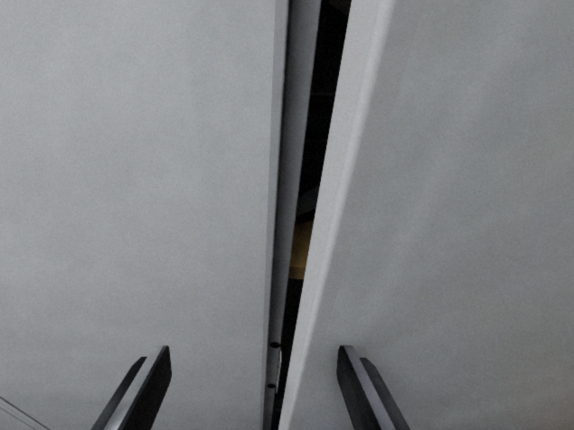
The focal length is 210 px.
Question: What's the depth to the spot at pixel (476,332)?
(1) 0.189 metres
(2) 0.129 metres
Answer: (2)

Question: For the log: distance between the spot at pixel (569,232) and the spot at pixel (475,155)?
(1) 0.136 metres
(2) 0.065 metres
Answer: (2)

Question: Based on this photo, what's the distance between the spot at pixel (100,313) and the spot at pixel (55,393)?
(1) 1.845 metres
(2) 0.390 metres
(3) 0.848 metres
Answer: (2)

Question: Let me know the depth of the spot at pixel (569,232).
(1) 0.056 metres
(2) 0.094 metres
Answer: (2)

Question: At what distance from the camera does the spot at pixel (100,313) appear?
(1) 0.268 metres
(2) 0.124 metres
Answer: (1)

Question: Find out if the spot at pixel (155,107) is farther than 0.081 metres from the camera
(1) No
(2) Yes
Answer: (2)

